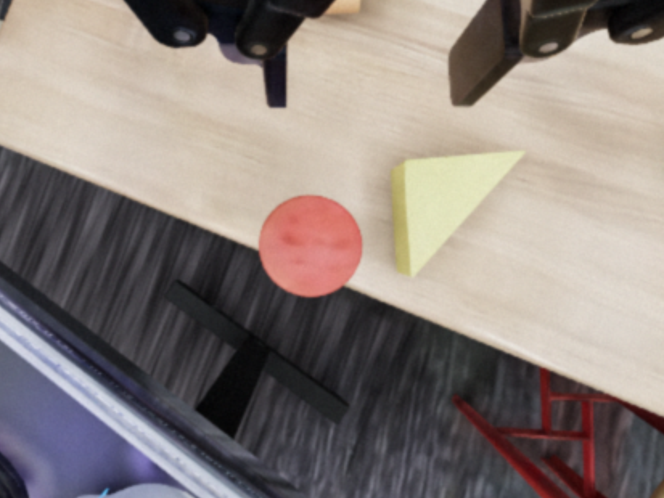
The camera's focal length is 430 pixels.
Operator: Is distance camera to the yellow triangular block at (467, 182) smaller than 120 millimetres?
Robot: no
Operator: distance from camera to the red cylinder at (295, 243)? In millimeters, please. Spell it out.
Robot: one hundred fifty-six millimetres
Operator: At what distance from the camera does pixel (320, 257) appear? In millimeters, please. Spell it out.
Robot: one hundred fifty-seven millimetres
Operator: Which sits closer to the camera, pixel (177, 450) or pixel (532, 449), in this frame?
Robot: pixel (177, 450)
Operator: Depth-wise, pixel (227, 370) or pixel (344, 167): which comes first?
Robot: pixel (344, 167)
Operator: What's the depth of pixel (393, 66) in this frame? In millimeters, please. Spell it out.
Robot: three hundred six millimetres
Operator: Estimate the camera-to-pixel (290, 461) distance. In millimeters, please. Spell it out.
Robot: one thousand three hundred twenty-four millimetres
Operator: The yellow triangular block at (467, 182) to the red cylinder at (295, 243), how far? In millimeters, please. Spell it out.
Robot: one hundred fifty-five millimetres
